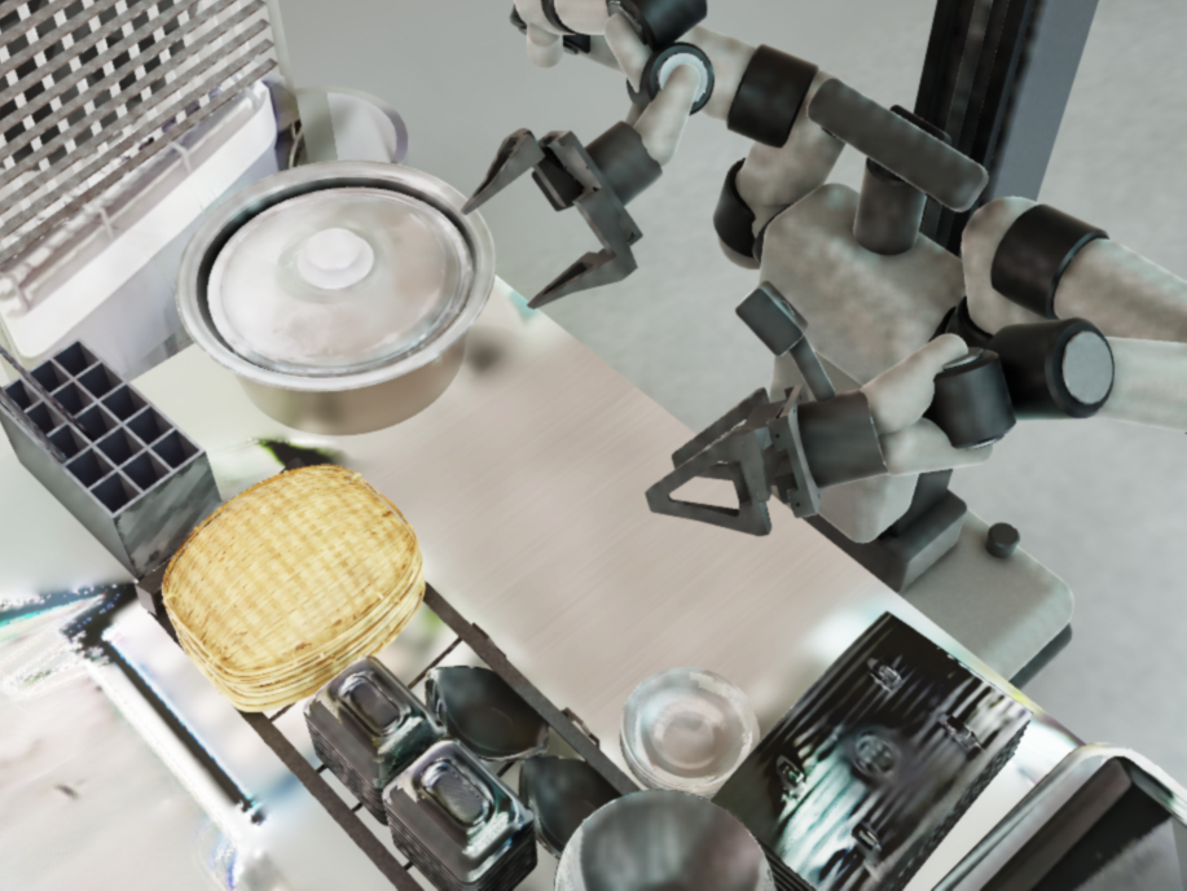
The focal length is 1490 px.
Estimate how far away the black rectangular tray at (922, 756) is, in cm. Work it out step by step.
Physical size ≈ 12.6 cm
Opposite edges: (798, 700), (944, 821)
Size in the image = √((944 − 798)² + (821 − 700)²) = 190 px
Distance from the camera = focal length × physical size / size in the image = 1490 × 12.6 / 190 = 98.8 cm
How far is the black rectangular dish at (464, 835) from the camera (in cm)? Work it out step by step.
Physical size ≈ 8.7 cm
Opposite edges: (412, 761), (504, 853)
Size in the image = √((504 − 412)² + (853 − 761)²) = 130 px
Distance from the camera = focal length × physical size / size in the image = 1490 × 8.7 / 130 = 99.7 cm
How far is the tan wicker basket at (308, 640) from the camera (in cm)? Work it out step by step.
Physical size ≈ 18.5 cm
Opposite edges: (192, 644), (381, 493)
Size in the image = √((381 − 192)² + (644 − 493)²) = 242 px
Distance from the camera = focal length × physical size / size in the image = 1490 × 18.5 / 242 = 113.9 cm
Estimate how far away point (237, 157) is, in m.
2.011
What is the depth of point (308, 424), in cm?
131.3
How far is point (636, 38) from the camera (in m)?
1.161
